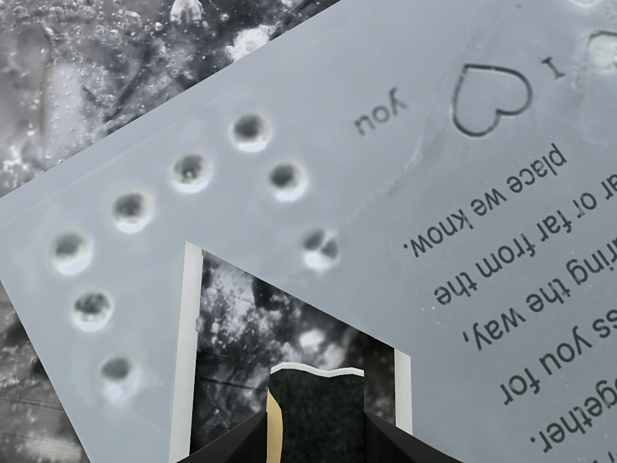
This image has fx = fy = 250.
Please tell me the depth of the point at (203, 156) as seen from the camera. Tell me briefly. Depth: 89 mm.
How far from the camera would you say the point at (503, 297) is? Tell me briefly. Somewhere near 84 mm.
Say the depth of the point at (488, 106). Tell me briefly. Estimated at 90 mm.
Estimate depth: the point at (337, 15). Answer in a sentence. The point at (337, 15) sits about 93 mm away.
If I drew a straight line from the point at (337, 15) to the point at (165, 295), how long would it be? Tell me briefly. About 120 mm, straight-line.
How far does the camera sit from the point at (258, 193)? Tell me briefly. Looks like 88 mm.
